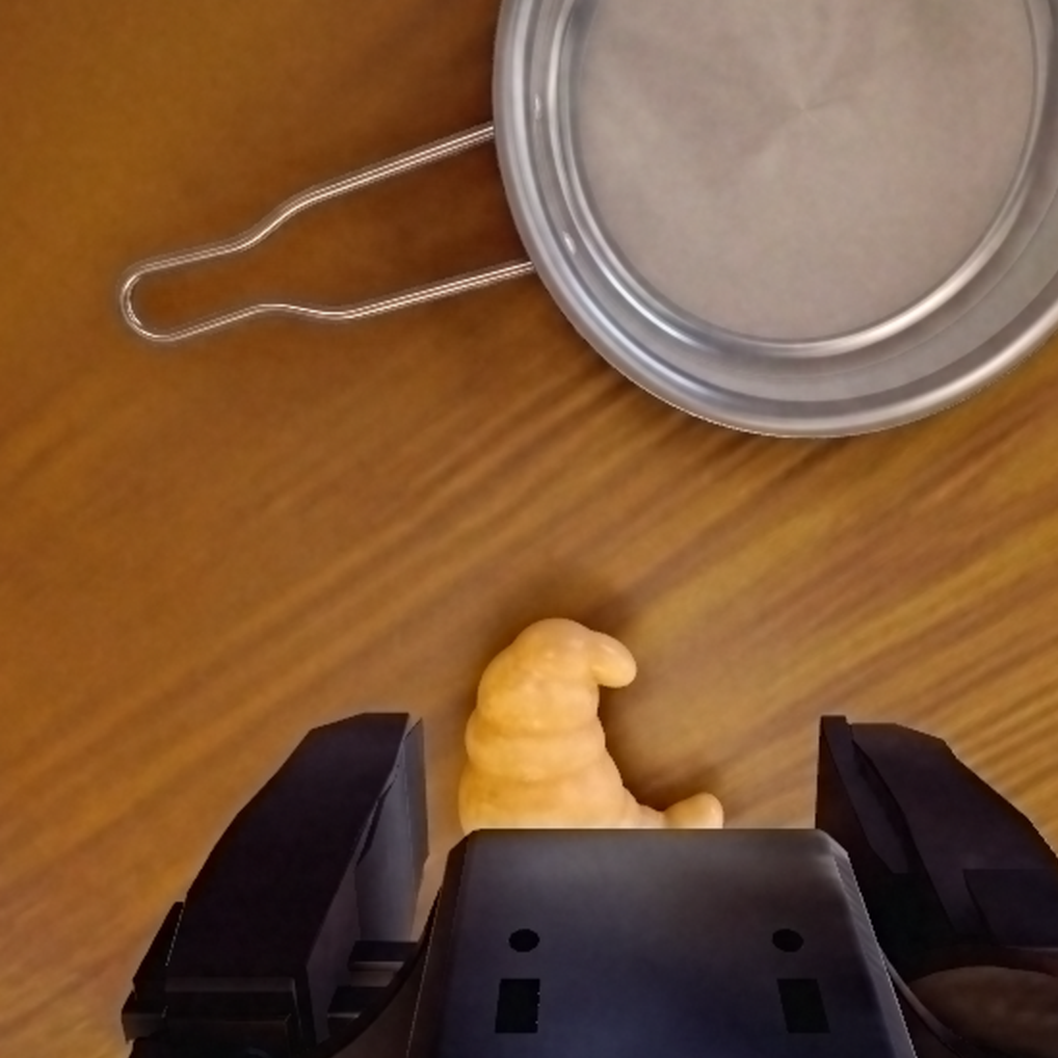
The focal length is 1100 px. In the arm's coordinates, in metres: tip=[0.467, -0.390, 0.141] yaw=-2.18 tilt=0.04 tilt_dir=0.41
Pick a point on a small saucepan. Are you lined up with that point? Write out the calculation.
Small saucepan: at (638, 143)
Where the gripper would land: (628, 580)
Offset right in the picture ≈ 0.002 m
Offset up in the picture ≈ 0.082 m
Picture right, in the arm's axes = (cos(yaw), sin(yaw)) = (cos(-2.18), sin(-2.18)) = (-0.572, -0.820)
Picture up, in the arm's axes = (-sin(yaw), cos(yaw)) = (0.820, -0.572)
Move = offset right * picture right + offset up * picture up = 0.002 * (-0.572, -0.820) + 0.082 * (0.820, -0.572) = (0.066, -0.049) m
Target = tip + move = (0.467, -0.390) + (0.066, -0.049) = (0.533, -0.439) m
Distance to move = sqrt(0.066^2 + (-0.049)^2) = 0.082 m
Lined up (within 0.02 m)? 0.082 >= 0.02, so no
